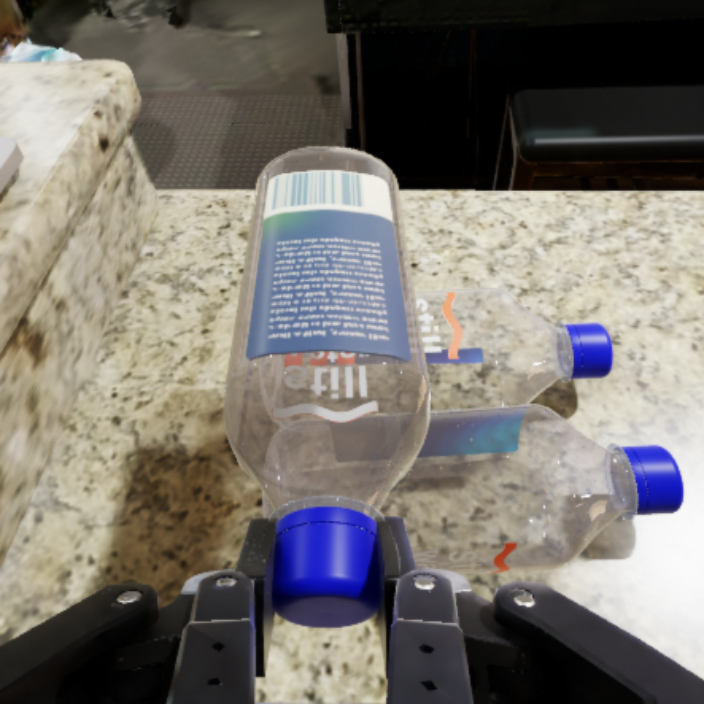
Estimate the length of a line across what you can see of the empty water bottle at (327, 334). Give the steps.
Physical span: about 5.9 cm
Endpoints: (234, 334), (422, 334)
Apparent span = 422 - 234 = 188 px
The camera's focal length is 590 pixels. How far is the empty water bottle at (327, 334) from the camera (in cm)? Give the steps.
Distance from the camera = focal length * physical span / apparent span = 590 * 5.9 / 188 = 18.5 cm
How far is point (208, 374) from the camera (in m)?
0.365
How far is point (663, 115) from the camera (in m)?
1.112
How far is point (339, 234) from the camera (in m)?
0.208
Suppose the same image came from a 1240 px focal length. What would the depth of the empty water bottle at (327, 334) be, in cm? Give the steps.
Distance from the camera = focal length * physical span / apparent span = 1240 * 5.9 / 188 = 38.9 cm
